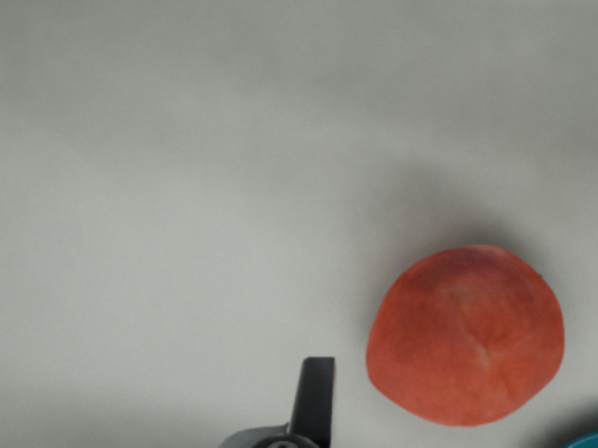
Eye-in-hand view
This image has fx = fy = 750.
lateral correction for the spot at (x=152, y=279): 9.1 cm to the left
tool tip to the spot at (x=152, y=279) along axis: 5.7 cm
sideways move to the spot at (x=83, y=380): 11.3 cm to the left
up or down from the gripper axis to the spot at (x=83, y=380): down
